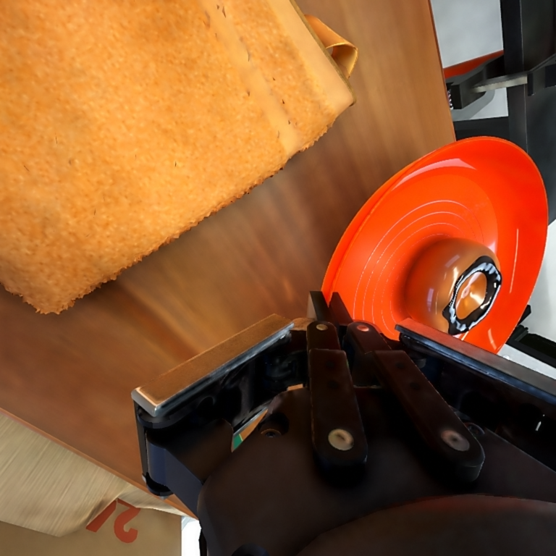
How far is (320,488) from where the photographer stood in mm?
66

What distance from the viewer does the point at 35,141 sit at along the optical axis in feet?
0.390

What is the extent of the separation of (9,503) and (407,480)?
21.0 centimetres

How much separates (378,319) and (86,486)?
0.212 m

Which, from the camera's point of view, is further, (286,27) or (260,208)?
(260,208)

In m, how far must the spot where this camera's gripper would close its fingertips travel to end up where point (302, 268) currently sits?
0.059

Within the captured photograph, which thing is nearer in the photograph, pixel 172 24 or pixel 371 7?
pixel 172 24

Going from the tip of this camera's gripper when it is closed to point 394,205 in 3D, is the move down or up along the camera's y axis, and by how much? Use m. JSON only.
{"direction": "up", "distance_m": 0.056}

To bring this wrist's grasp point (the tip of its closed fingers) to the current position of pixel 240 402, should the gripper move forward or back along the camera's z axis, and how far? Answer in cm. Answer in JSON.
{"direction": "back", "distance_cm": 6.5}

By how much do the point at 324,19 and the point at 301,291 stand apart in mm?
162

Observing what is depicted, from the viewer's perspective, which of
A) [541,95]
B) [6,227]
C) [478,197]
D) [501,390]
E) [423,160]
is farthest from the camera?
[541,95]

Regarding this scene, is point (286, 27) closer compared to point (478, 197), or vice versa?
point (286, 27)

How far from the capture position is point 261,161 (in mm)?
154

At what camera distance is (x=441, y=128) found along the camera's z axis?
0.777 ft

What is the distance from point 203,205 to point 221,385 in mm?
90

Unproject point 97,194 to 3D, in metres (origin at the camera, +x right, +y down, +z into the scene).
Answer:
(-0.074, -0.034, 0.131)

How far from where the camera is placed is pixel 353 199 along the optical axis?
22.4cm

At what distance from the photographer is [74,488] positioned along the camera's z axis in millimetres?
196

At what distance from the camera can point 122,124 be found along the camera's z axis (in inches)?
5.06

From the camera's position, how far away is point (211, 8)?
0.131 meters

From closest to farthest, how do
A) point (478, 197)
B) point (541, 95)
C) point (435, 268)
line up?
point (435, 268) < point (478, 197) < point (541, 95)

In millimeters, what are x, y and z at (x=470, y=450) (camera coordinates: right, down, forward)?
(41, 37, 69)

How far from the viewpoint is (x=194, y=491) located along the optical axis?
75mm

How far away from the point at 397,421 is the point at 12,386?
0.636ft

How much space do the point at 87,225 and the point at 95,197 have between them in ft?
0.040

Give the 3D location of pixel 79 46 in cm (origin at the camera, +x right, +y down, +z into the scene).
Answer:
(-7.2, -8.4, 11.7)

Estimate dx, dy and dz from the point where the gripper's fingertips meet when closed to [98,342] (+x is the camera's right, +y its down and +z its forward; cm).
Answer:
(-12.5, 2.1, 1.1)
